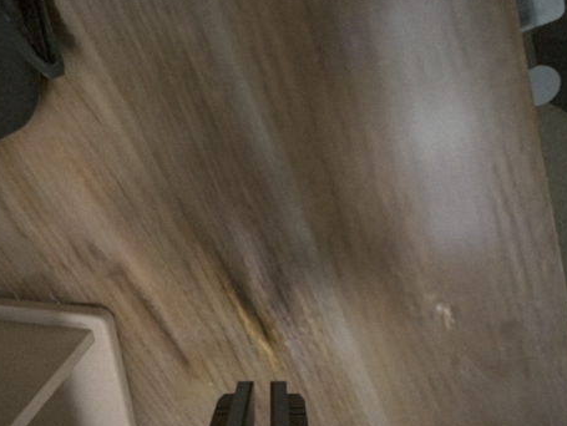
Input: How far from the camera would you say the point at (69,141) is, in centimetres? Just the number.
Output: 20.6
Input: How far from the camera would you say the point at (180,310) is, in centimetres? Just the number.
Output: 23.7
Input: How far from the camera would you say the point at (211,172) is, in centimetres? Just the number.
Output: 20.0
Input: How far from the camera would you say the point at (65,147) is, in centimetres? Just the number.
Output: 20.8
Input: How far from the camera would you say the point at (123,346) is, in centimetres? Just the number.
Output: 25.5
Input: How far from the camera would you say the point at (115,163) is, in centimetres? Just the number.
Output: 20.7
